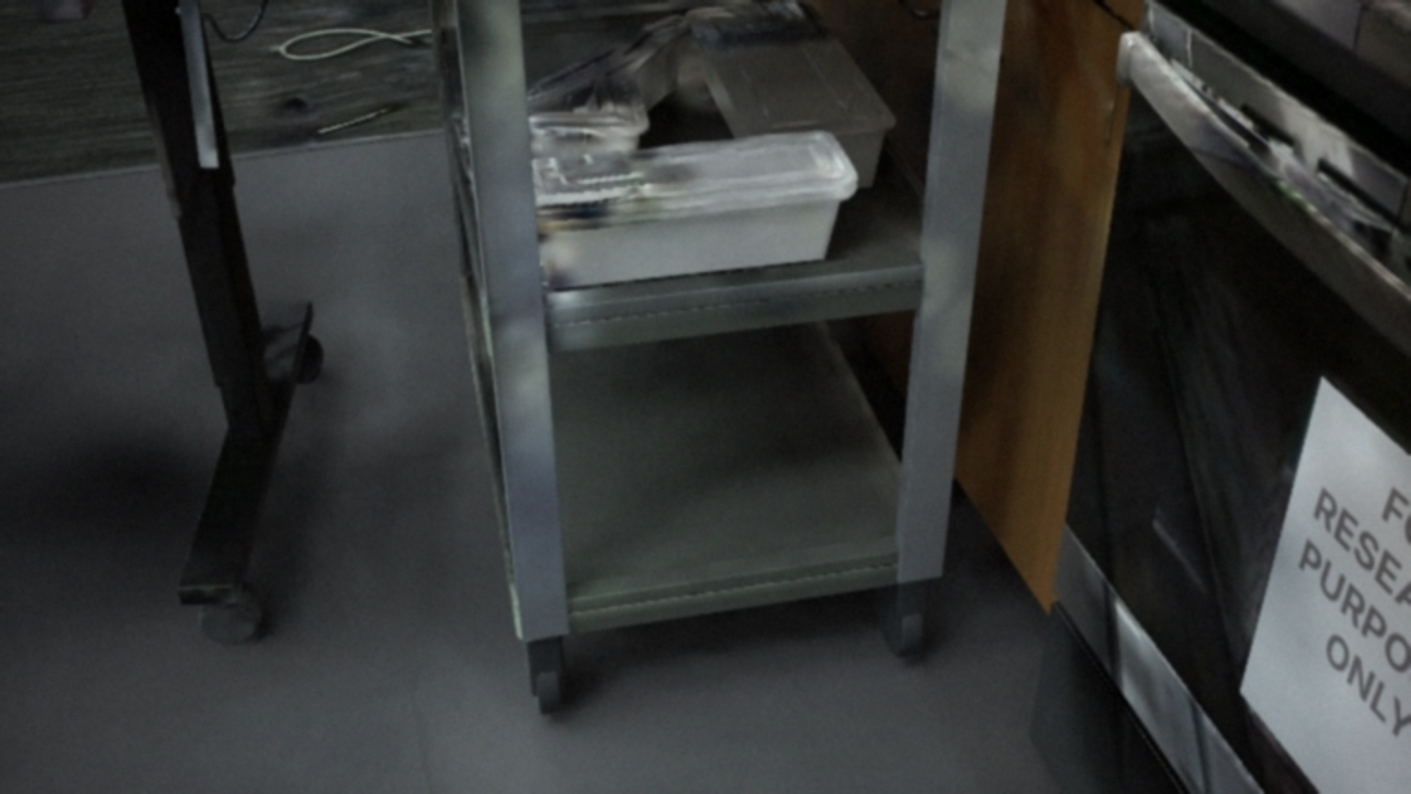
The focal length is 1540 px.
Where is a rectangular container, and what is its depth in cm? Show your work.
Position in the image: (660, 186)
Opposite edges: (690, 143), (704, 271)
Size in pixels = √((704 - 690)² + (271 - 143)²) = 129 px
Actual size ≈ 11.4 cm
Distance = focal length × actual size / size in pixels = 1540 × 11.4 / 129 = 136.1 cm
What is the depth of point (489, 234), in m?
1.233
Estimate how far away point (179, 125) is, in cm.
157.4
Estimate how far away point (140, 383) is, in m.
2.079
